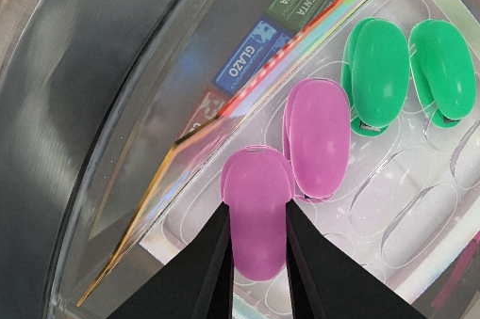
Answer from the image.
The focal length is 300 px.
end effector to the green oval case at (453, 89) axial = 3.1 cm
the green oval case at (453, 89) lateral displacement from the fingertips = Right: 9.3 cm
